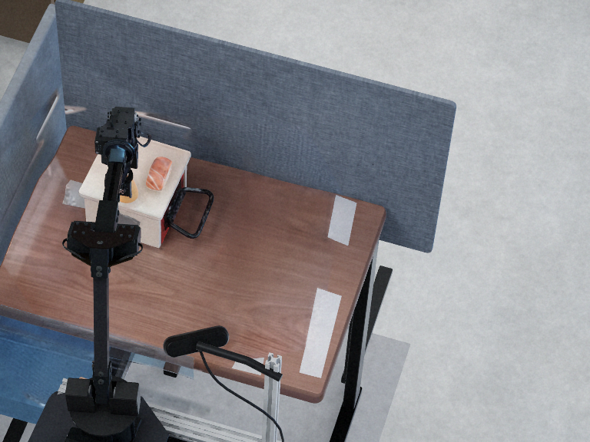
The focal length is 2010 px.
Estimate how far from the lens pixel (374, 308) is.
~4.02 meters
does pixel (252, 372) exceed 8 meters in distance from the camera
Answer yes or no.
no
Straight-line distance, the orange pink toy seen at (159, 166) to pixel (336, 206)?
~0.32 meters
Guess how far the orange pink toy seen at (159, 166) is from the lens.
~3.27 meters
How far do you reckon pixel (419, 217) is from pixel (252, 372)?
~0.42 meters
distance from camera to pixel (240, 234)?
~3.36 meters
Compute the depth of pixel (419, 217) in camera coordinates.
~3.41 meters
